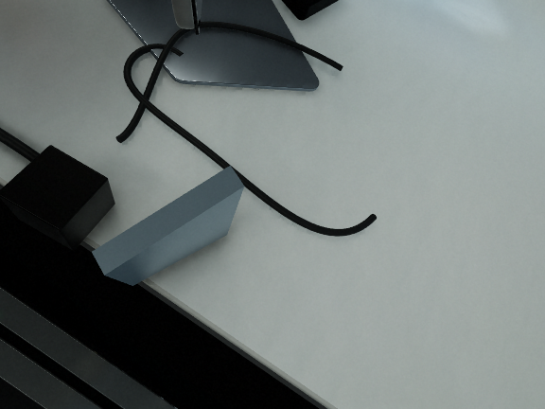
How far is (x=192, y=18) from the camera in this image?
23.7 cm

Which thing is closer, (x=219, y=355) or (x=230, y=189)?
(x=230, y=189)

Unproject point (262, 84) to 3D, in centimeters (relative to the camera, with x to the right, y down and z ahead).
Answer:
(-1.0, -11.6, 37.0)

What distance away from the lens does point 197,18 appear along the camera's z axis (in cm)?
23.9

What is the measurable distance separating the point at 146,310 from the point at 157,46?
0.287 m

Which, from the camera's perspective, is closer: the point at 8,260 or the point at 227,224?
the point at 227,224

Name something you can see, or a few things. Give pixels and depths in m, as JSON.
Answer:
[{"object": "angular block", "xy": [143, 256], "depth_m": 0.228}]

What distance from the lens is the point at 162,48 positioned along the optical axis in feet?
1.177

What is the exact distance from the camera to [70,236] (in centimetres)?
25.0

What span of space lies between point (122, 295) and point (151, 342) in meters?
0.064

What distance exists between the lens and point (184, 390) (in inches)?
16.69

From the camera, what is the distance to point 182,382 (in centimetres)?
42.7

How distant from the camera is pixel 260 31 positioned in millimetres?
392

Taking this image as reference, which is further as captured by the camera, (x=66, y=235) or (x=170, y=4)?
(x=170, y=4)

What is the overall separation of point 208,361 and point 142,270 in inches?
9.32

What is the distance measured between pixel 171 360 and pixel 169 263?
0.212 meters

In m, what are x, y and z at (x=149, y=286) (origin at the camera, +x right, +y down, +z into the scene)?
(-0.087, 0.058, 0.273)

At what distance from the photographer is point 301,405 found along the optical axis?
0.444 meters
